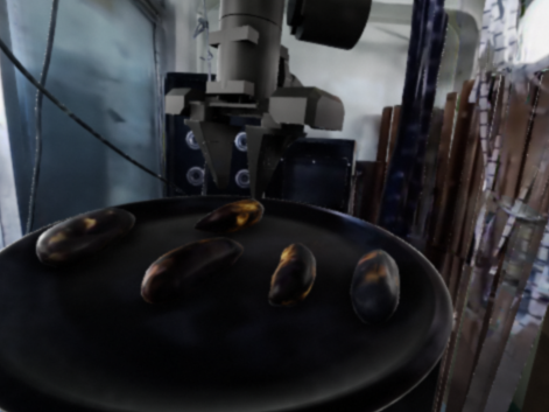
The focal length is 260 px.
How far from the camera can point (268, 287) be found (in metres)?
0.178

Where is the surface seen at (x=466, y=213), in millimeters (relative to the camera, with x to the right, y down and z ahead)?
(877, 29, 1176)

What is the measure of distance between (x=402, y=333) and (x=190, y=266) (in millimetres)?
121

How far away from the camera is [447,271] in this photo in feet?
4.203

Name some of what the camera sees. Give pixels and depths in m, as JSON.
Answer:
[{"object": "speckled elongated food", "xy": [234, 222], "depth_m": 0.262}, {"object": "curved elongated food", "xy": [283, 292], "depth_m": 0.149}, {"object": "elongated blotchy food", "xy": [375, 281], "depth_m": 0.150}, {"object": "elongated brown food", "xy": [178, 263], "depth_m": 0.155}]

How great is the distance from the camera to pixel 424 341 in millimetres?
118

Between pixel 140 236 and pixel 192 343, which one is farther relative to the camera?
pixel 140 236

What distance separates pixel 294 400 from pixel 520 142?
133.7 cm

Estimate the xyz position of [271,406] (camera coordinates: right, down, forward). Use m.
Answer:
(-0.001, 0.067, 0.091)

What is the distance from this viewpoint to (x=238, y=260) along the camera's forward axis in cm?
21.1

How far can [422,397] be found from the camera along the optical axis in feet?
0.512

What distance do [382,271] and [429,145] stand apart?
5.432 ft

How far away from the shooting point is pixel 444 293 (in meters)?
0.156

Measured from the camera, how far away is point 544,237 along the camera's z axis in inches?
33.70

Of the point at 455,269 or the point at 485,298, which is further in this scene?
the point at 455,269

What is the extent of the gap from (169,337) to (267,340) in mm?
47

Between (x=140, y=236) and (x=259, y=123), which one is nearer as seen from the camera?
(x=140, y=236)

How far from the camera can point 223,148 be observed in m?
0.281
